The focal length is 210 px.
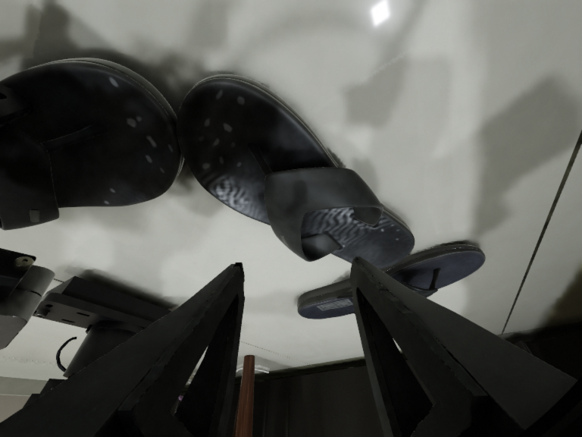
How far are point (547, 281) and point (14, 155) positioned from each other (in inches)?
25.88

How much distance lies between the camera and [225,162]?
16.1 cm

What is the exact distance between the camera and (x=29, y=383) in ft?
2.651

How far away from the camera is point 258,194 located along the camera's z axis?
0.185 metres

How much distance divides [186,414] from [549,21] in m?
0.262

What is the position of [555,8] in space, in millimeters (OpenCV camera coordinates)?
(149, -118, 118)

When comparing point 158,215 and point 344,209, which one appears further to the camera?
point 158,215

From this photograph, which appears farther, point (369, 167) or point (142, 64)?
point (369, 167)

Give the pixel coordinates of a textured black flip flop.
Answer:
(235, 116)

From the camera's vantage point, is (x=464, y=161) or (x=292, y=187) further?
(x=464, y=161)

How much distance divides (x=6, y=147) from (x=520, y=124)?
34.0 cm

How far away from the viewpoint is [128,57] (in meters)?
0.127

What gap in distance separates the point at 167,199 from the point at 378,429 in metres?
0.847

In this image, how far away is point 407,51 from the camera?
0.129m

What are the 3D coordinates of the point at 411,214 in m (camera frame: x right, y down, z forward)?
(0.133, -0.005, 0.232)

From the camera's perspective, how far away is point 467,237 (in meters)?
0.265

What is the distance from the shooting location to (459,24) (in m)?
0.121

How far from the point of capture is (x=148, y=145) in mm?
149
